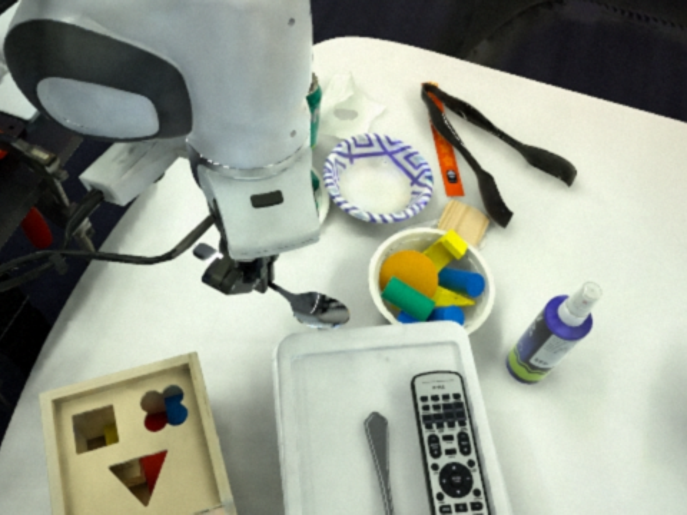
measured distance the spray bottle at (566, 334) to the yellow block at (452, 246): 0.175 m
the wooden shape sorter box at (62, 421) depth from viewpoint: 0.577 m
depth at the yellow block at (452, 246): 0.774 m
